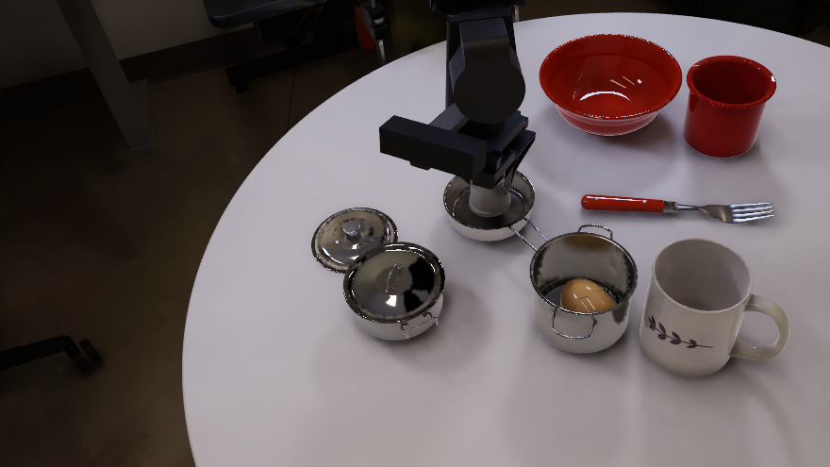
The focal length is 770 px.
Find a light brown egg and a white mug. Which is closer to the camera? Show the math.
Light brown egg: at (580, 286), depth: about 70.6 cm
White mug: at (679, 316), depth: about 63.0 cm
Comparison: 63.0 < 70.6
Closer to the camera: white mug
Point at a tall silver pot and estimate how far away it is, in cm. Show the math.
Position in the image: (604, 326)
Endpoints: (532, 293), (636, 284)
Size in pixels = sqrt((636 - 532)^2 + (293 - 284)^2) = 104 px
Physical size: about 9.1 cm
Depth = focal length * physical size / size in pixels = 770 * 9.1 / 104 = 67.4 cm
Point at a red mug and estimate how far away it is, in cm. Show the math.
Position in the image: (710, 109)
Endpoints: (724, 157), (733, 55)
Size in pixels = sqrt((733 - 724)^2 + (157 - 55)^2) = 102 px
Physical size: about 11.4 cm
Depth = focal length * physical size / size in pixels = 770 * 11.4 / 102 = 86.1 cm
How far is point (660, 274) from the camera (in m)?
0.688
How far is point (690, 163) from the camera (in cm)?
86.6
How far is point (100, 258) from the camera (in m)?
1.866
